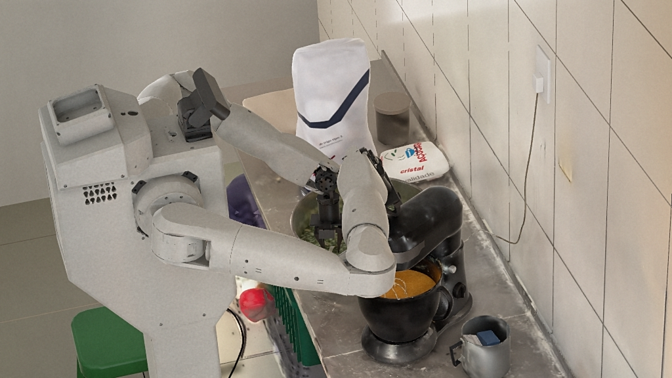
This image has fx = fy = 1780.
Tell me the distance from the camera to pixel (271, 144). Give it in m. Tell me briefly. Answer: 4.66 meters or so.
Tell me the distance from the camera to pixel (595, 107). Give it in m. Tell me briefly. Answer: 3.89 meters or so.
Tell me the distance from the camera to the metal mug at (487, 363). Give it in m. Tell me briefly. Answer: 4.42 meters or so.
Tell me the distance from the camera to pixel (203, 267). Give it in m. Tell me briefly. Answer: 3.89 meters or so.
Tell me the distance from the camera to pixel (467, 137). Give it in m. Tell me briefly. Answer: 4.98 meters or so.
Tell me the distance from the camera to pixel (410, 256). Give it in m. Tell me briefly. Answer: 4.38 meters or so.
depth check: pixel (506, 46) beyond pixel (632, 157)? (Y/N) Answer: Y
